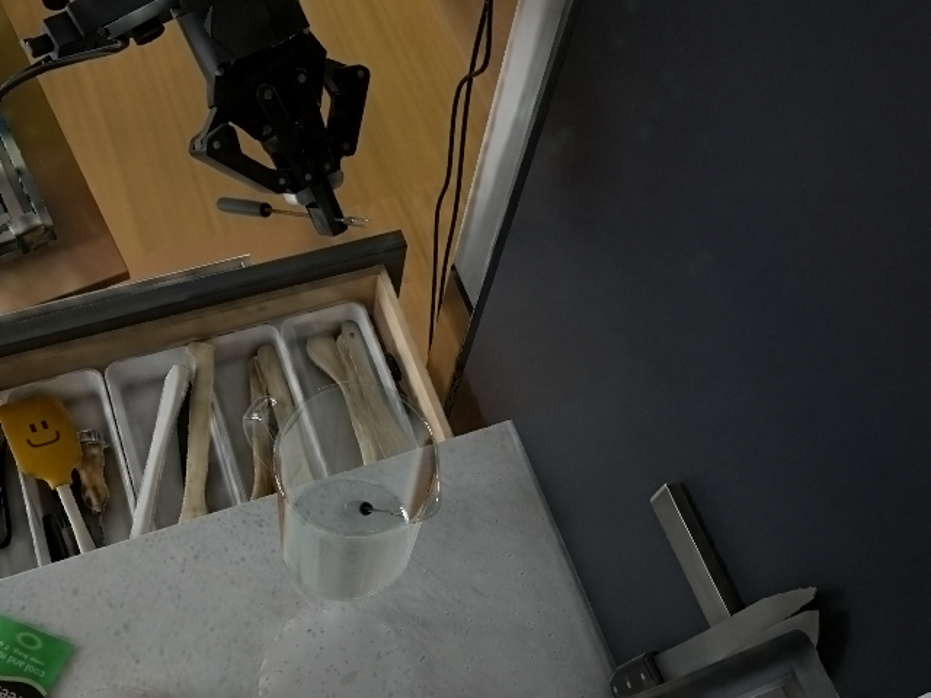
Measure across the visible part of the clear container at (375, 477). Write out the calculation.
Actual span ≈ 12.4 cm
Edge pixels: (277, 508), (440, 457)
Span in the image = sqrt((440 - 277)^2 + (508 - 457)^2) = 171 px
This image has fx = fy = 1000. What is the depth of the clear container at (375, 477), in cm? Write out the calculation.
Distance from the camera = focal length * actual span / span in the image = 1000 * 12.4 / 171 = 72.5 cm
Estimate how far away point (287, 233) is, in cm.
208.3
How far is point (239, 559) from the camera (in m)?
0.863
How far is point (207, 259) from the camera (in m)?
2.027
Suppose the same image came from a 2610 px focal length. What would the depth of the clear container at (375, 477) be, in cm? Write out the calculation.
Distance from the camera = focal length * actual span / span in the image = 2610 * 12.4 / 171 = 189.3 cm
